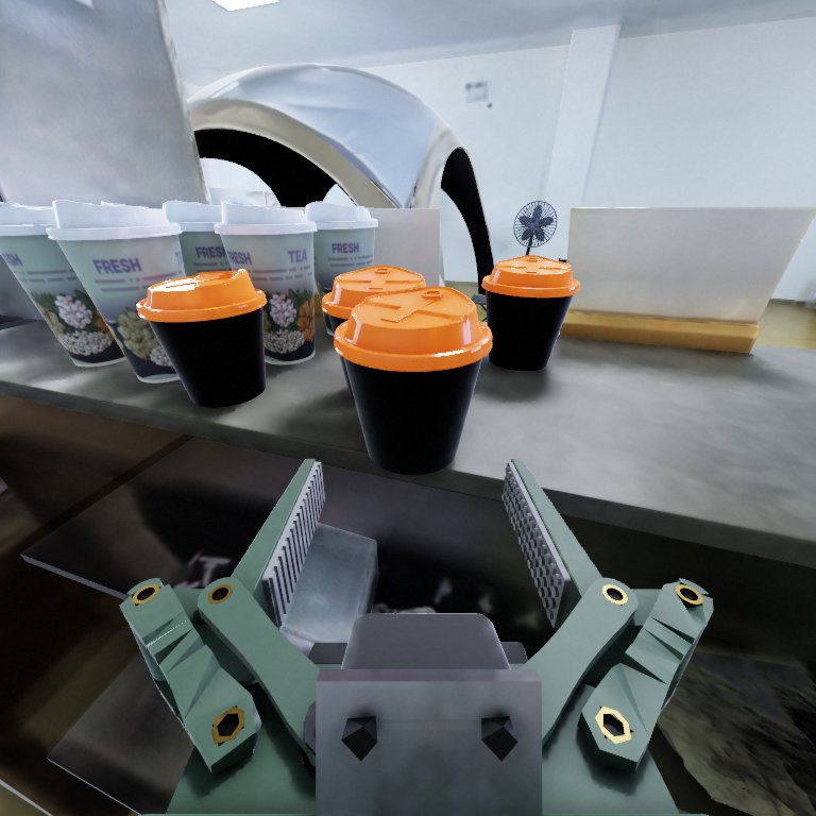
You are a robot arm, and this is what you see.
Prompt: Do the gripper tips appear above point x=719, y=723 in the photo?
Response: yes

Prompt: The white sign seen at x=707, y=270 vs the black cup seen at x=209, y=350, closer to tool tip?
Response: the black cup

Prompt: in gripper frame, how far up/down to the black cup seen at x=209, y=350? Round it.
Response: up 3 centimeters

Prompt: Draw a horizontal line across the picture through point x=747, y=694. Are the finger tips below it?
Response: no

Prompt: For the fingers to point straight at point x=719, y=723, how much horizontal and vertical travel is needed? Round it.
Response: right 30 centimeters / down 32 centimeters

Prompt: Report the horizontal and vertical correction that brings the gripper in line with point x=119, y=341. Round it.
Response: left 26 centimeters / up 3 centimeters

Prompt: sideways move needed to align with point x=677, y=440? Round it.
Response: right 19 centimeters

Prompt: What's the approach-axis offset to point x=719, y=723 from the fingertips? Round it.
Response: 4 centimeters

